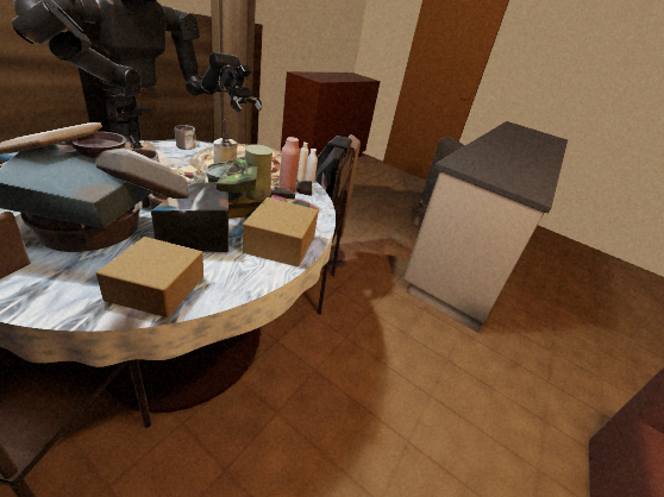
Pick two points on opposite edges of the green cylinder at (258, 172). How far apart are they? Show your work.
Physical size ≈ 19.1 cm
Edge pixels: (258, 145), (258, 200)
Size in pixels = 200 - 145 = 55 px
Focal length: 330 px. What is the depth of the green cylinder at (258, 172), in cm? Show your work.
Distance = focal length · physical size / size in pixels = 330 · 19.1 / 55 = 114.6 cm
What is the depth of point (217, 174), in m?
1.080
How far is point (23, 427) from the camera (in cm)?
78.7
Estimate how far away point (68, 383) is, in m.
0.887
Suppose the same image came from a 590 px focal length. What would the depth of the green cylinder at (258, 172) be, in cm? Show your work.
Distance = focal length · physical size / size in pixels = 590 · 19.1 / 55 = 204.9 cm
